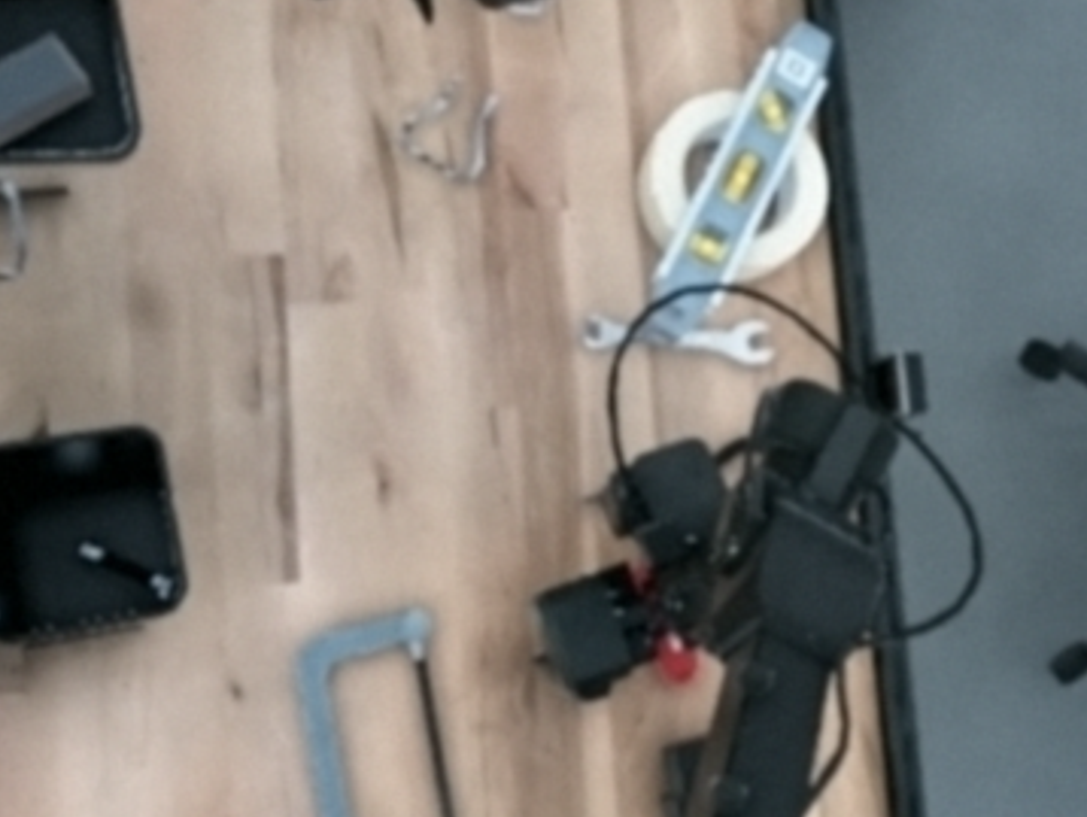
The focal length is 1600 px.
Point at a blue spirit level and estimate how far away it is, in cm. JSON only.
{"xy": [803, 53], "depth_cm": 104.4}
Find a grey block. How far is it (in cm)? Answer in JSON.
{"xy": [28, 86], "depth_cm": 66.9}
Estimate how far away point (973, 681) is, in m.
1.878
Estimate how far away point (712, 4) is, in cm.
109.0
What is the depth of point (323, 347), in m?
0.970
